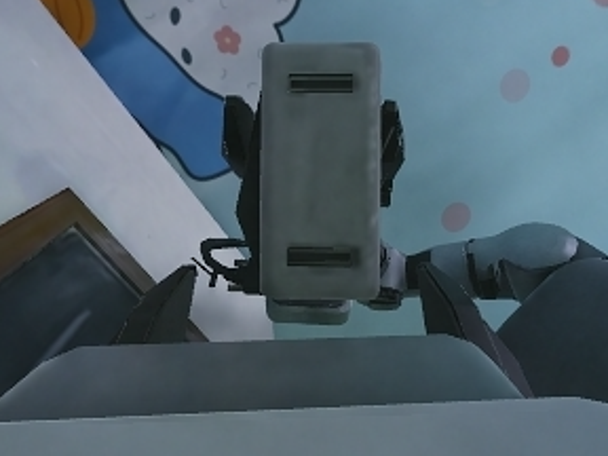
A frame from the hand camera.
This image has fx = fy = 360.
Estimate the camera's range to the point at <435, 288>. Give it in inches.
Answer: 4.6
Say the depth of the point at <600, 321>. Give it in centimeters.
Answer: 25.3
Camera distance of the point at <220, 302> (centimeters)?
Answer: 43.3
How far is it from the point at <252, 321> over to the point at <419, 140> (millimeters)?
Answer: 365
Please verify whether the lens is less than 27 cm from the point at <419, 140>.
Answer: Nope
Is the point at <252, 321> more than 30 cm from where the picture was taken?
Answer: Yep
